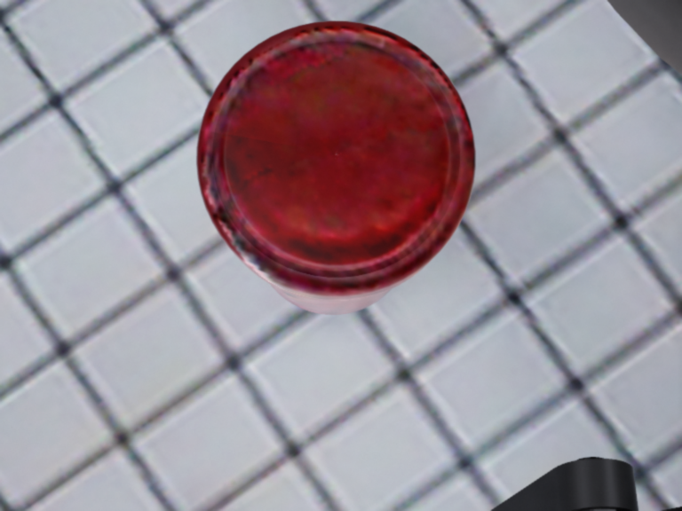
For this image, is the surface at (x=268, y=51) less than 50 cm away from the camera? Return a boolean. Answer: true
What is the direct line distance between the surface at (x=260, y=231) and the surface at (x=319, y=239) in centimetres? Tell me briefly. Answer: Straight line: 1.3 cm.
What's the z-distance of the surface at (x=319, y=239) from the camera in centimetres? Tell me briefly. Answer: It's roughly 25.8 cm from the lens.
Distance between the surface at (x=382, y=160) and the surface at (x=390, y=197) please
Answer in centimetres. Tell me briefly. Answer: The distance is about 0.8 cm.
How far is it from the surface at (x=268, y=51) over to the surface at (x=402, y=251) in centimetres? Tell me briefly. Answer: Straight line: 5.3 cm.
